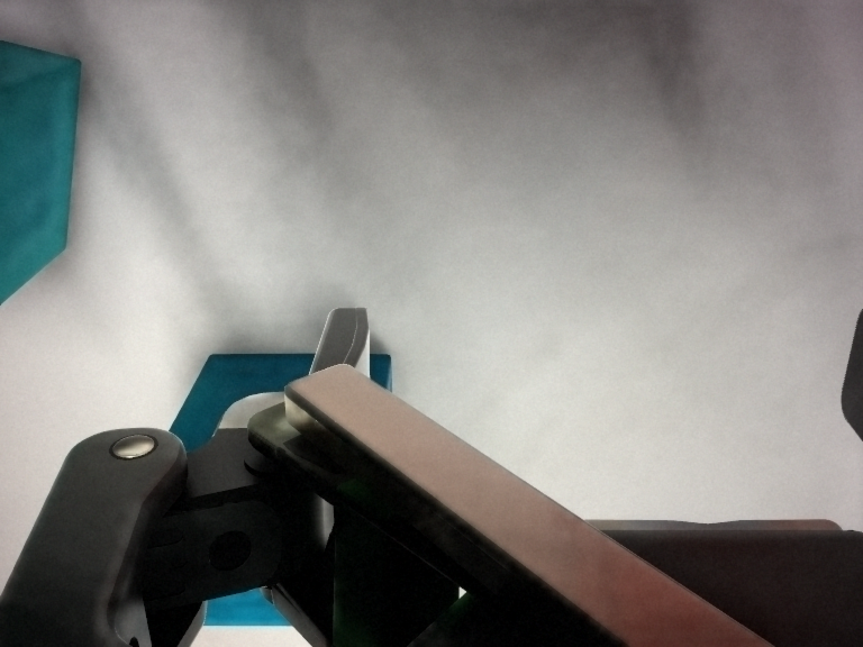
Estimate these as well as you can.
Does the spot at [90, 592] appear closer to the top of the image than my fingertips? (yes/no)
No.
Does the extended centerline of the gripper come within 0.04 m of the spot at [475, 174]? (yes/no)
yes
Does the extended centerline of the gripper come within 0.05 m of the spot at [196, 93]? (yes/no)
no
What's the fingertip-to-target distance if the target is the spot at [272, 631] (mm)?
It measures 195 mm.
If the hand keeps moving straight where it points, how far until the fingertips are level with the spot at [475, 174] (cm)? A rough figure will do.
Something like 8 cm.
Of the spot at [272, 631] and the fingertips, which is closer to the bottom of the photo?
The spot at [272, 631] is nearer the bottom of the photo than the fingertips.
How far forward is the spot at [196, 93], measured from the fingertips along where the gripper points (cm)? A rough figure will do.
8 cm forward.
